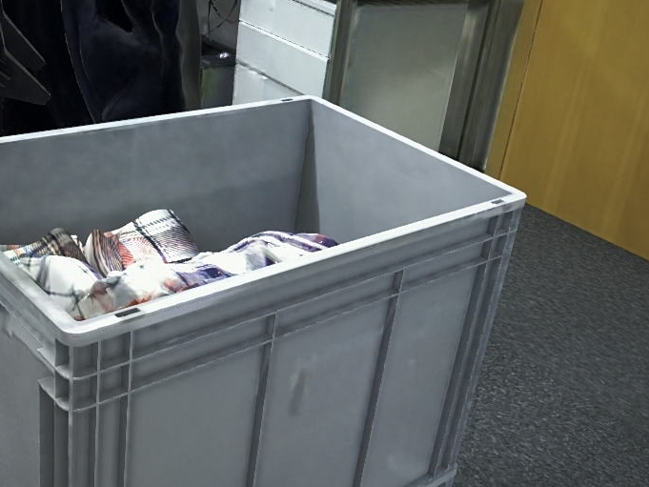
- Depth estimate for pixel (x=458, y=166), please. Measure in inches.
- 43.6 inches
- Distance from camera: which is greater, pixel (x=422, y=209) or pixel (x=489, y=480)?
- pixel (x=489, y=480)
- Could you figure out which of pixel (x=387, y=284) and pixel (x=159, y=319) is farther away?
- pixel (x=387, y=284)
- is pixel (x=281, y=263) further away than 40 inches from cam
Reply YES or NO.
- NO
- For the log: distance between pixel (x=422, y=209) and pixel (x=281, y=263), in inches?
- 15.4 inches
- Compute the depth of pixel (x=415, y=242) in camera coordinates. Measure in inches.
- 37.4 inches
